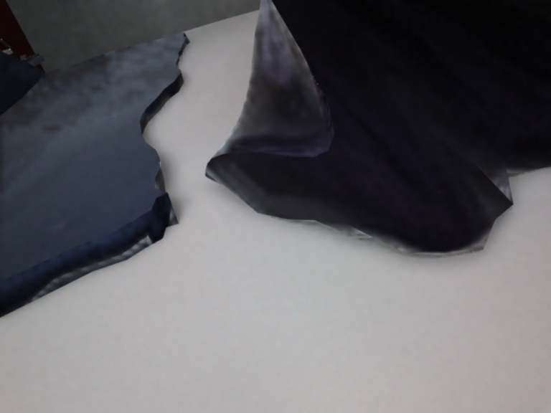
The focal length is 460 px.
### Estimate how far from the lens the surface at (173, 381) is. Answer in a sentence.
Its depth is about 12.6 cm.

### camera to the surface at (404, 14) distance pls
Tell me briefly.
Roughly 15.8 cm from the viewpoint.

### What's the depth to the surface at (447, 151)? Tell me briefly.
Close to 14.1 cm.

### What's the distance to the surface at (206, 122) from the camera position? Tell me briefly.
Approximately 31.1 cm.

